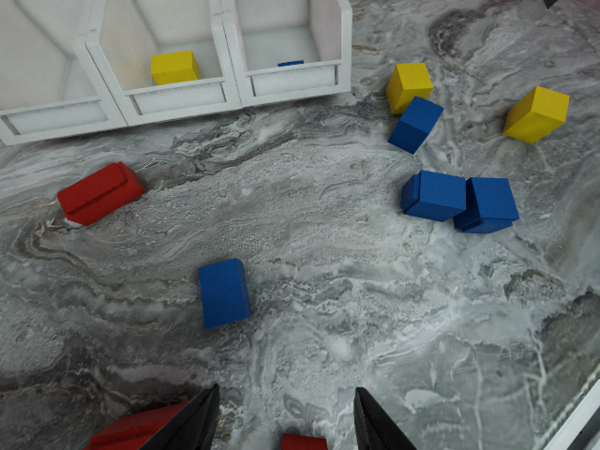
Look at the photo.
Q: Please report the distance between the lens and the blue toy brick at pixel [224, 292]. Give it in centimetres.
A: 16.8 cm.
Q: I need to know which is nearer the camera, the red toy brick at pixel [107, 186] or the point at [405, 57].
A: The red toy brick at pixel [107, 186].
Q: Estimate the distance from the camera to the yellow toy brick at pixel [399, 93]. Give it in centimetres.
A: 23.2 cm.
Q: Let me know the depth of the point at [273, 49]. Give it in centimetres.
A: 29.0 cm.
Q: How far is the point at [15, 171] from the red toy brick at pixel [107, 186], in centimetres?
A: 14.4 cm.
Q: Would you say the point at [515, 333] or the point at [163, 154] is farther from the camera?
A: The point at [163, 154].
